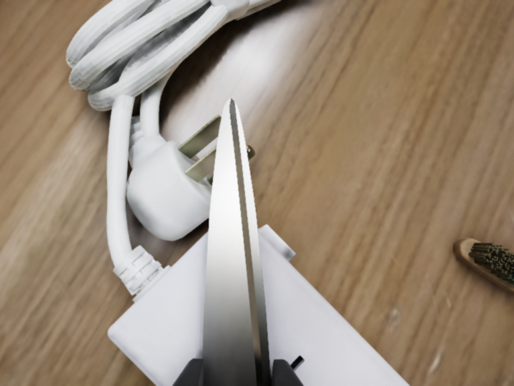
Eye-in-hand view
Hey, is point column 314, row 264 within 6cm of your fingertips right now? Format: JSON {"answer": false}
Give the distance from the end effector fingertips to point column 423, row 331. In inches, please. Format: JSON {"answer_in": 3.9}
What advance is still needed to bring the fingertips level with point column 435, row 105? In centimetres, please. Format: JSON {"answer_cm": 9.7}
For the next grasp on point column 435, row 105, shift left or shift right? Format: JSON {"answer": "right"}
